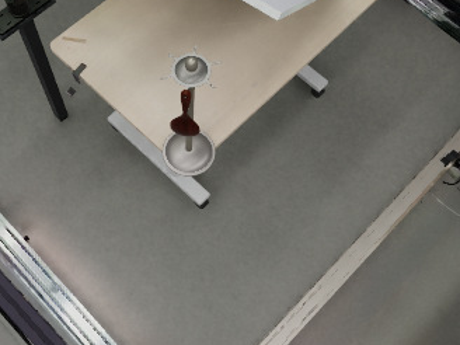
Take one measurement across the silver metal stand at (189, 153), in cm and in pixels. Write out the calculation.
Physical size ~ 14.9 cm
Opposite edges: (162, 155), (215, 152)
Size in pixels = sqrt((215 - 162)**2 + (155 - 152)**2) = 53 px
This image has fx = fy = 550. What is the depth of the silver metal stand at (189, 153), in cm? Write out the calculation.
Depth = focal length * physical size / size in pixels = 550 * 14.9 / 53 = 154.6 cm
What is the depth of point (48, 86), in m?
2.02
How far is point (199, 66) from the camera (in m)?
1.18
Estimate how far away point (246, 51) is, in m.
1.68
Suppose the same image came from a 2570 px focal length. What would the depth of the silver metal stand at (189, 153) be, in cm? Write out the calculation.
Depth = focal length * physical size / size in pixels = 2570 * 14.9 / 53 = 722.5 cm
